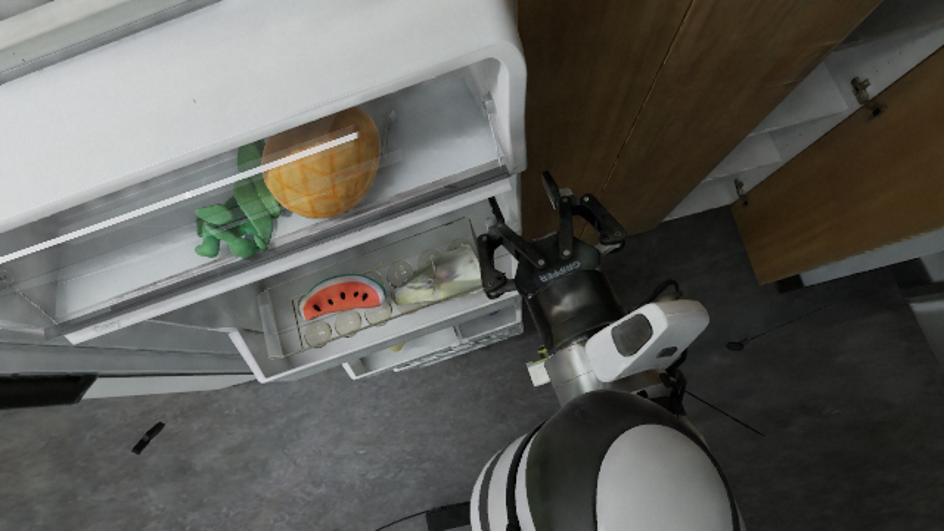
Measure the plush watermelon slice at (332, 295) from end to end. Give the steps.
Real span ≈ 12.7 cm
Endpoints: (300, 302), (382, 286)
Span in the image = √((382 - 300)² + (302 - 286)²) = 84 px
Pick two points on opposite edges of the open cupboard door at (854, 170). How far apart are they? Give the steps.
Real span ≈ 35.0 cm
Endpoints: (827, 133), (904, 240)
Span in the image = √((904 - 827)² + (240 - 133)²) = 132 px
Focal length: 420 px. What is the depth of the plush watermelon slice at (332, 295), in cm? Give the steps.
Depth = focal length × real span / span in the image = 420 × 12.7 / 84 = 63.5 cm
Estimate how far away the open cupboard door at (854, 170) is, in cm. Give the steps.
Depth = focal length × real span / span in the image = 420 × 35.0 / 132 = 111.4 cm
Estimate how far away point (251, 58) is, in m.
0.258
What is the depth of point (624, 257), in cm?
185.5
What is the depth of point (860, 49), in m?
1.038
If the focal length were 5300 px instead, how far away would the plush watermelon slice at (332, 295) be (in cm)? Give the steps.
Depth = focal length × real span / span in the image = 5300 × 12.7 / 84 = 801.3 cm
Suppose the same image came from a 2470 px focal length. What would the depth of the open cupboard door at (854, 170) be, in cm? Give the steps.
Depth = focal length × real span / span in the image = 2470 × 35.0 / 132 = 654.9 cm
